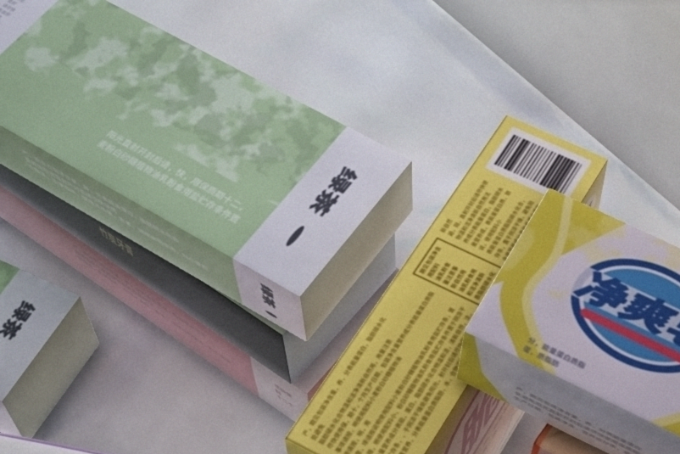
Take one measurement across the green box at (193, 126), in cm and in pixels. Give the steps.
Physical size ≈ 7.7 cm
Edges: (129, 238), (229, 65)
Apparent size = √((229 − 129)² + (238 − 65)²) = 200 px
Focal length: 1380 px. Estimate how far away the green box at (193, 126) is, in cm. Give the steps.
Depth = focal length × physical size / apparent size = 1380 × 7.7 / 200 = 53.1 cm
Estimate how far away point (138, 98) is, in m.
0.522
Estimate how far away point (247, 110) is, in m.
0.519
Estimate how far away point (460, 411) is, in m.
0.458
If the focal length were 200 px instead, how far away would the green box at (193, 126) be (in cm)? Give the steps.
Depth = focal length × physical size / apparent size = 200 × 7.7 / 200 = 7.7 cm
